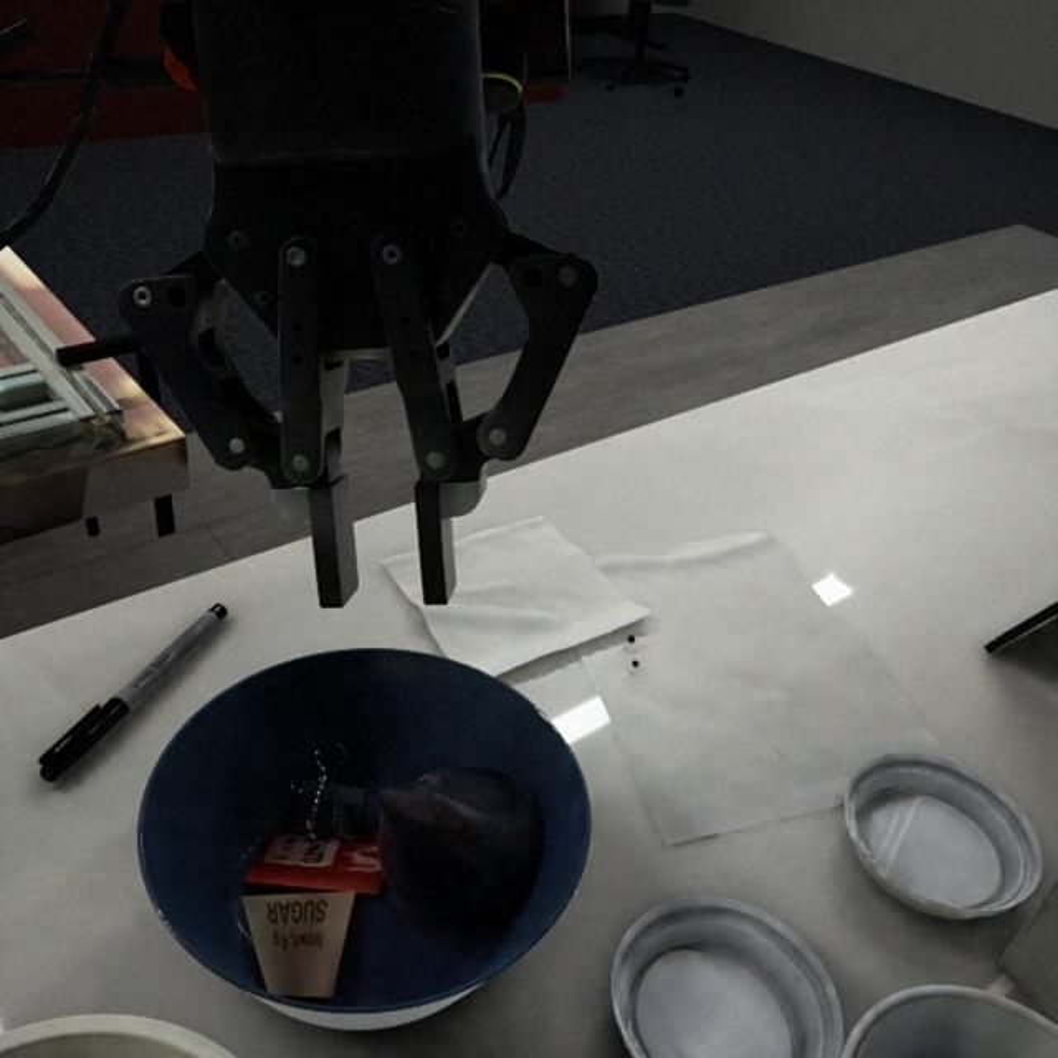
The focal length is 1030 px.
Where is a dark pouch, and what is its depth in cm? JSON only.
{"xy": [467, 857], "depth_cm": 41.4}
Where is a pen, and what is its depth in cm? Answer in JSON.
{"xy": [100, 718], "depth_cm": 50.1}
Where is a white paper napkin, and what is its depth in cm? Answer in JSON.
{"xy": [764, 680], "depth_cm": 58.7}
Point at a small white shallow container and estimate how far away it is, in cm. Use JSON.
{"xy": [967, 847], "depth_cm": 50.2}
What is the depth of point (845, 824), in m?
0.512
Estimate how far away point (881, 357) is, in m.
0.967
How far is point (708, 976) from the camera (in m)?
0.432
